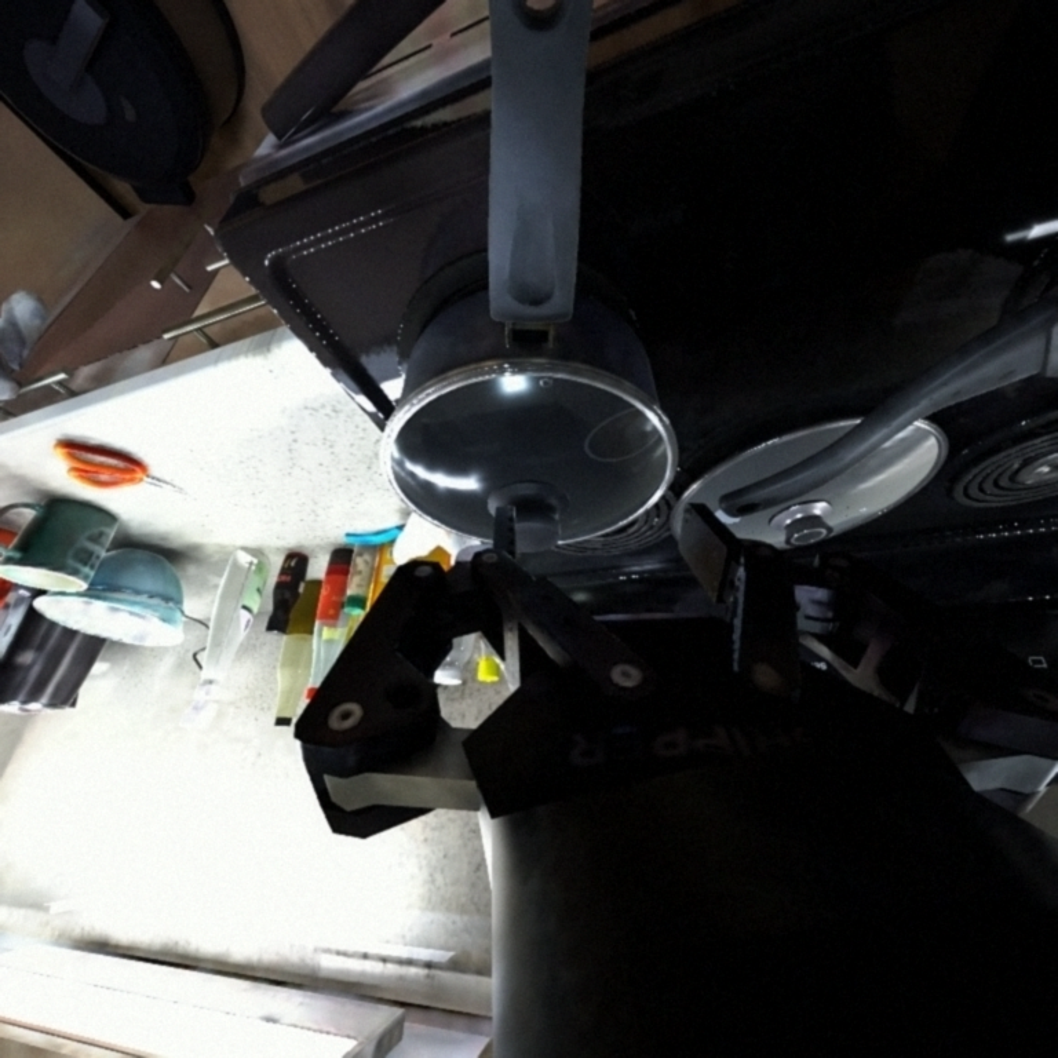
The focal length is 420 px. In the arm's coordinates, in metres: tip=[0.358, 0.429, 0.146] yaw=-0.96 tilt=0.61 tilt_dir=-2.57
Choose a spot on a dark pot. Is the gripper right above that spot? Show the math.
Dark pot: at (528, 298)
Spot straight below the gripper: (584, 381)
Gap right in the picture ≈ -0.029 m
Gap up in the picture ≈ 0.034 m
Picture right, in the arm's axes = (cos(yaw), sin(yaw)) = (cos(-0.96), sin(-0.96)) = (0.574, -0.819)
Picture up, in the arm's axes = (-sin(yaw), cos(yaw)) = (0.819, 0.574)
Move = gap right * picture right + gap up * picture up = -0.029 * (0.574, -0.819) + 0.034 * (0.819, 0.574) = (0.011, 0.043) m
Target = tip + move = (0.358, 0.429) + (0.011, 0.043) = (0.369, 0.472) m
Distance to move = sqrt(0.011^2 + 0.043^2) = 0.044 m
Lined up (within 0.02 m)? 0.044 >= 0.02, so no
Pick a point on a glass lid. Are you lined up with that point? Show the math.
Glass lid: at (561, 480)
Spot straight below the gripper: (584, 381)
Gap right in the picture ≈ -0.008 m
Gap up in the picture ≈ -0.062 m
Picture right, in the arm's axes = (cos(yaw), sin(yaw)) = (cos(-0.96), sin(-0.96)) = (0.574, -0.819)
Picture up, in the arm's axes = (-sin(yaw), cos(yaw)) = (0.819, 0.574)
Move = gap right * picture right + gap up * picture up = -0.008 * (0.574, -0.819) + (-0.062) * (0.819, 0.574) = (-0.055, -0.029) m
Target = tip + move = (0.358, 0.429) + (-0.055, -0.029) = (0.303, 0.400) m
Distance to move = sqrt((-0.055)^2 + (-0.029)^2) = 0.062 m
Lined up (within 0.02 m)? 0.062 >= 0.02, so no
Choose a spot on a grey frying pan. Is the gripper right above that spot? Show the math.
Grey frying pan: at (981, 356)
Spot straight below the gripper: (584, 381)
Gap right in the picture ≈ 0.223 m
Gap up in the picture ≈ -0.007 m (measured parallel to the ground, though from here the point appears above the landing spot)
Picture right, in the arm's axes = (cos(yaw), sin(yaw)) = (cos(-0.96), sin(-0.96)) = (0.574, -0.819)
Picture up, in the arm's axes = (-sin(yaw), cos(yaw)) = (0.819, 0.574)
Move = gap right * picture right + gap up * picture up = 0.223 * (0.574, -0.819) + (-0.007) * (0.819, 0.574) = (0.122, -0.187) m
Target = tip + move = (0.358, 0.429) + (0.122, -0.187) = (0.480, 0.242) m
Distance to move = sqrt(0.122^2 + (-0.187)^2) = 0.223 m
Lined up (within 0.02 m)? 0.223 >= 0.02, so no
